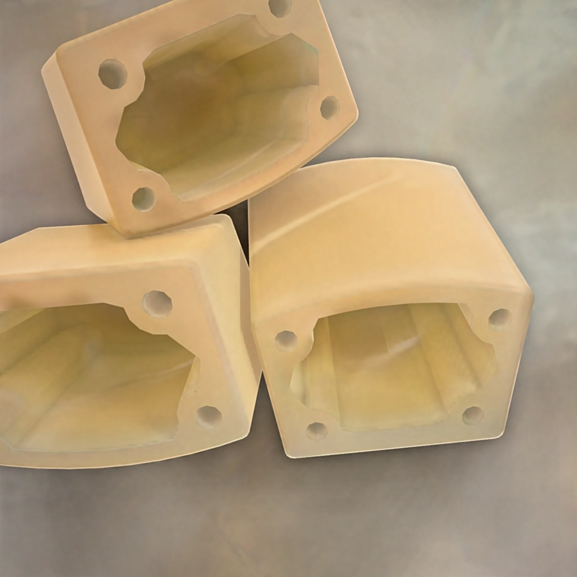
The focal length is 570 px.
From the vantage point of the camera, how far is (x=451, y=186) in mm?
95

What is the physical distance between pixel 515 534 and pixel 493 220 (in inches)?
2.25

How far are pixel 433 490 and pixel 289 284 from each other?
0.052 meters

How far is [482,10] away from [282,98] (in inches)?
2.46

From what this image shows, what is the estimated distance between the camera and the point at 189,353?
91 mm

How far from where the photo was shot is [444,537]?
0.100m

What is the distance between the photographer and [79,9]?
11.6 cm

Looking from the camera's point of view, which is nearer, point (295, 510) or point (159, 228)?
point (159, 228)

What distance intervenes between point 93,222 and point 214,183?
0.040 m

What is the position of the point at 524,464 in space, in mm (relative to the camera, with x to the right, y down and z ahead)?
(42, 32, 103)

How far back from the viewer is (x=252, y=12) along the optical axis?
0.221 feet

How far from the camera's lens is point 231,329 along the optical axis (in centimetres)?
6.8

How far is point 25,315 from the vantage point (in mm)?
69

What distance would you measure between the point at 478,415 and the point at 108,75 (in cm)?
6.6

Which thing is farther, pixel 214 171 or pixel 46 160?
pixel 46 160

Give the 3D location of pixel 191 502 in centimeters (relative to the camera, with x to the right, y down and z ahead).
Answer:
(-1.7, 3.7, 10.0)

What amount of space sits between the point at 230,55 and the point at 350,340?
0.047 metres

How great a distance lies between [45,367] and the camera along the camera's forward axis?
0.259 feet

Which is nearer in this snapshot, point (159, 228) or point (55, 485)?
point (159, 228)

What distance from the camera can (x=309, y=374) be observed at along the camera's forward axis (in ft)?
0.273

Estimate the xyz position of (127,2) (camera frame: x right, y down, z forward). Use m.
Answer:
(-0.033, -0.058, 0.117)
